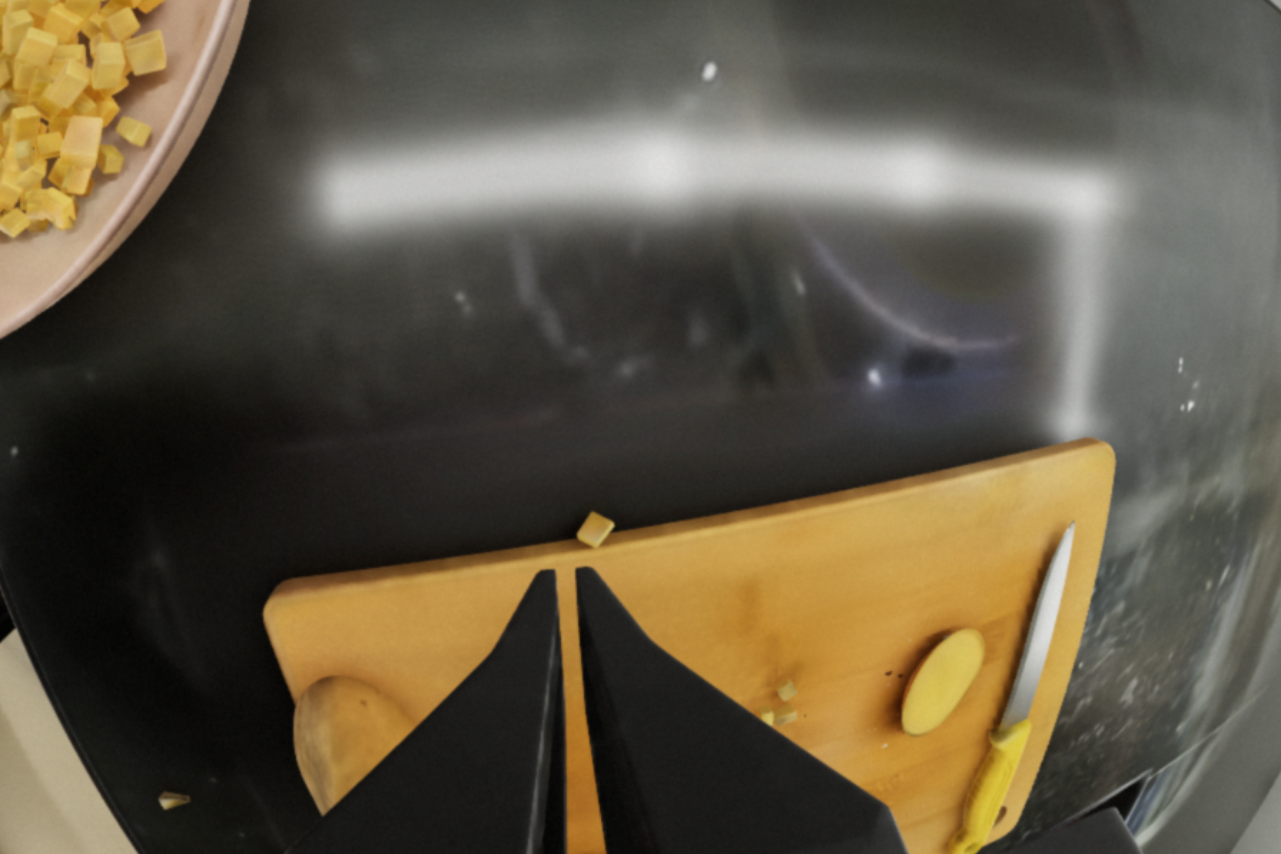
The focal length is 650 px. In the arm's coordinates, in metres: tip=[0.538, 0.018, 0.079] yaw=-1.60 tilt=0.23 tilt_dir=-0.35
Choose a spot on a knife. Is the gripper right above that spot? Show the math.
Knife: at (996, 764)
Where the gripper would land: (537, 466)
Error right in the picture ≈ 0.198 m
Error up in the picture ≈ -0.159 m
Picture right, in the arm's axes = (cos(yaw), sin(yaw)) = (cos(-1.60), sin(-1.60)) = (-0.029, -1.000)
Picture up, in the arm's axes = (-sin(yaw), cos(yaw)) = (1.000, -0.029)
Move = error right × picture right + error up × picture up = 0.198 × (-0.029, -1.000) + (-0.159) × (1.000, -0.029) = (-0.165, -0.193) m
New position = tip + move = (0.538, 0.018) + (-0.165, -0.193) = (0.373, -0.175) m
Distance to move = √((-0.165)² + (-0.193)²) = 0.254 m
Lined up (within 0.02 m)? 0.254 ≥ 0.02, so no
